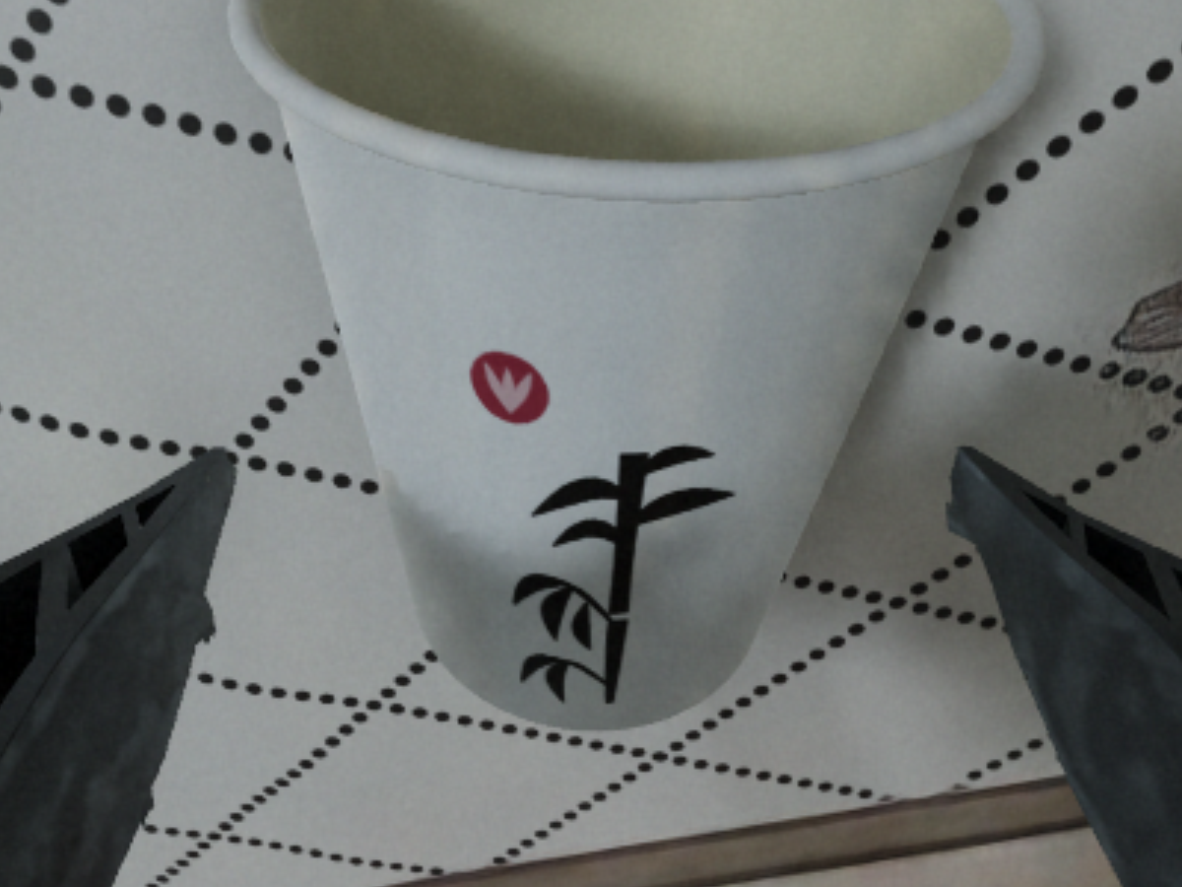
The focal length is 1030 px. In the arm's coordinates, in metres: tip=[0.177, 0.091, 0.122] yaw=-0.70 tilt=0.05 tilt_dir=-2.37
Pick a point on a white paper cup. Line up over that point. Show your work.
White paper cup: at (613, 90)
Spot straight below the gripper: (577, 313)
Offset right in the picture ≈ 0.004 m
Offset up in the picture ≈ 0.035 m
Picture right, in the arm's axes = (cos(yaw), sin(yaw)) = (cos(-0.70), sin(-0.70)) = (0.765, -0.644)
Picture up, in the arm's axes = (-sin(yaw), cos(yaw)) = (0.644, 0.765)
Move = offset right × picture right + offset up × picture up = 0.004 × (0.765, -0.644) + 0.035 × (0.644, 0.765) = (0.026, 0.024) m
Target = tip + move = (0.177, 0.091) + (0.026, 0.024) = (0.203, 0.115) m
Distance to move = √(0.026² + 0.024²) = 0.035 m
Lined up before the move (within 0.02 m)? 0.035 ≥ 0.02, so no
